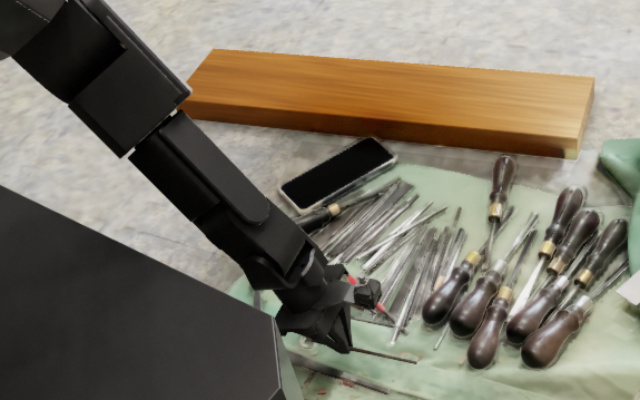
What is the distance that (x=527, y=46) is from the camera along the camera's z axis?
5.050 feet

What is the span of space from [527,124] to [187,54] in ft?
2.438

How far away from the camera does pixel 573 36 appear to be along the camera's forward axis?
1.534 meters

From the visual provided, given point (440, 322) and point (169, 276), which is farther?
point (440, 322)

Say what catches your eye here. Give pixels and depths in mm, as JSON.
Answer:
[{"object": "brown wooden plank", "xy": [410, 114], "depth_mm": 1385}, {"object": "carving chisel", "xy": [569, 205], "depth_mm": 1187}, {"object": "black handled chisel", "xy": [313, 220], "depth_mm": 1273}]

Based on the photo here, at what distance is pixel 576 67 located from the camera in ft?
4.806

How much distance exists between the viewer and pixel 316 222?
1.274m

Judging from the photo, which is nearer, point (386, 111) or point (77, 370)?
point (77, 370)

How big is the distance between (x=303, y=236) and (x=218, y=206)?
0.350ft

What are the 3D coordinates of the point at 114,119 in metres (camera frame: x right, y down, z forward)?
(-0.213, -0.084, 0.924)

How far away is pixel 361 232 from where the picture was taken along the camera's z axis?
126.5 centimetres

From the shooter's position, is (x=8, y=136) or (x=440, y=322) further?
(x=8, y=136)

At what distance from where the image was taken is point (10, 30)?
2.425ft

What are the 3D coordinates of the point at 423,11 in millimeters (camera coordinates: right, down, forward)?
(203, -370, 1692)

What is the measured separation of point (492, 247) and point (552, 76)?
1.170 feet

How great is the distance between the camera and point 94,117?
36.29 inches

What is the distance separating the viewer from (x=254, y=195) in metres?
0.972

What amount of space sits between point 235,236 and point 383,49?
0.755 m
